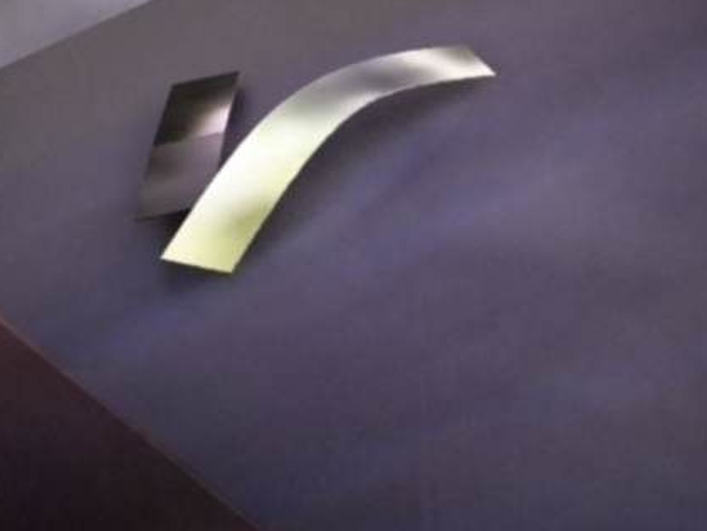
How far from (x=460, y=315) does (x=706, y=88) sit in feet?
0.194

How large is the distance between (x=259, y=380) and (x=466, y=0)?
11.7 cm

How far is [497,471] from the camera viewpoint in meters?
0.318

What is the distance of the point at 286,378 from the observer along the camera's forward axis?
1.167ft

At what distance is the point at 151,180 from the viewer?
41.8 centimetres

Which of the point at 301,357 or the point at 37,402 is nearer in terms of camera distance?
the point at 37,402

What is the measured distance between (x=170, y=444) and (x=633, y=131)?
0.259 ft

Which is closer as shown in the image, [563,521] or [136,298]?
[563,521]

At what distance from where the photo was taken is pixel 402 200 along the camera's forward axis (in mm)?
394

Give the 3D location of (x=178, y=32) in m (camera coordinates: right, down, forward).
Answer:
(-0.028, -0.037, 0.489)

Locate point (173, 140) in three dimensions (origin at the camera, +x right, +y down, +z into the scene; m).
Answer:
(-0.025, -0.018, 0.432)

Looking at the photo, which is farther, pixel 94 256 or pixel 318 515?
pixel 94 256

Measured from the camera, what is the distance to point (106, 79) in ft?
1.570

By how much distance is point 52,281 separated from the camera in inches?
16.03

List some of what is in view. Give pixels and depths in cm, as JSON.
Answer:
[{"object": "curved strip", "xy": [274, 158], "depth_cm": 40.3}]

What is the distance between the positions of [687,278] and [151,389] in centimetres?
6.5

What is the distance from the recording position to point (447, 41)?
1.459 feet

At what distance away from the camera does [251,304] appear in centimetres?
37.9
